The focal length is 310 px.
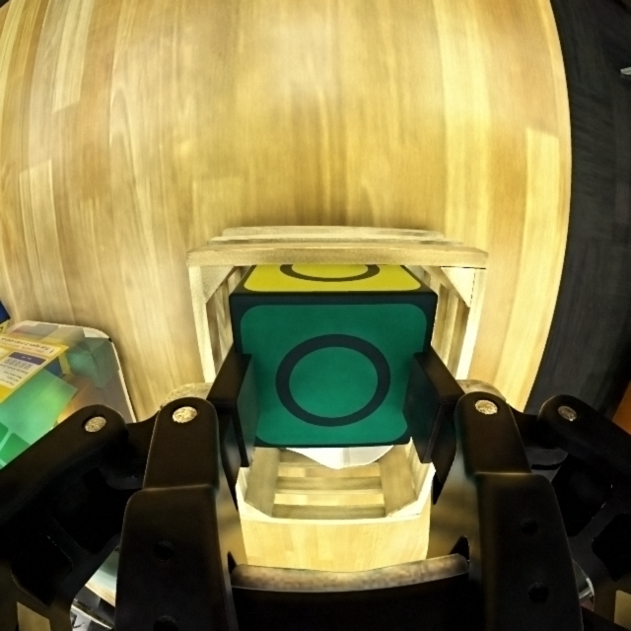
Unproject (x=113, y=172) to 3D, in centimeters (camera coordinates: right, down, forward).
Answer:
(-11.8, -8.4, 14.2)

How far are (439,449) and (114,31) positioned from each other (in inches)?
10.26

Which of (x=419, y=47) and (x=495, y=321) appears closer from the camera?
(x=419, y=47)

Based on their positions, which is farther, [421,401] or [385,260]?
[385,260]

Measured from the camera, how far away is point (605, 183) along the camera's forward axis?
73.8cm

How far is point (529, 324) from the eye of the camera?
17.4cm

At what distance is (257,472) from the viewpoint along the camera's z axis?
0.176 m

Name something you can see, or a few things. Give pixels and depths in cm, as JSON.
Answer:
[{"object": "puzzle cube", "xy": [331, 369], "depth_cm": 8.3}]

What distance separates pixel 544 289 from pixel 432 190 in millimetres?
102

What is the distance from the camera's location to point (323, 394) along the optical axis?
0.284 ft

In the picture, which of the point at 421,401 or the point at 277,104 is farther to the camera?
the point at 277,104

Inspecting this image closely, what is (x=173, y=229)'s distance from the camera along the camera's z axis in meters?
0.156

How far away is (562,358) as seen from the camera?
1005mm

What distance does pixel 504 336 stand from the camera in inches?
6.99

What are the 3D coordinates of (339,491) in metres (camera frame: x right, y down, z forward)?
(0.015, 0.113, 0.177)

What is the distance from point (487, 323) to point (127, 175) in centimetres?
23.3

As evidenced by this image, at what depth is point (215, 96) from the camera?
12.9cm

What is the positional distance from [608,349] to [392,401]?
64.19 inches
